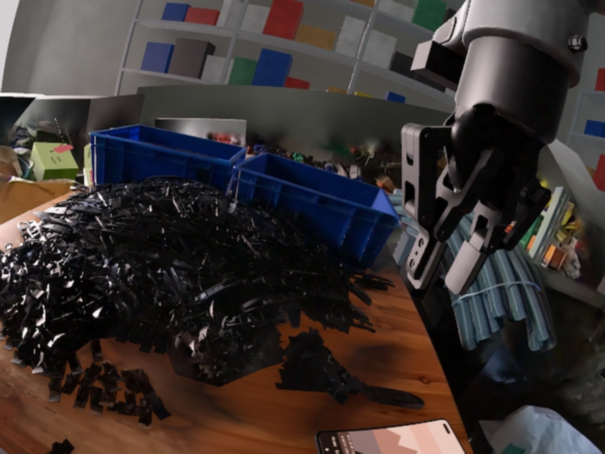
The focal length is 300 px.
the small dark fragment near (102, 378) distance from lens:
21 cm
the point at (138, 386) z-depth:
23 cm
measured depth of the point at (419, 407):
29 cm
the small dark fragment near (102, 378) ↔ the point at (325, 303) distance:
31 cm
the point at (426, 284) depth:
19 cm
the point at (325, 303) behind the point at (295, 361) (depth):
12 cm
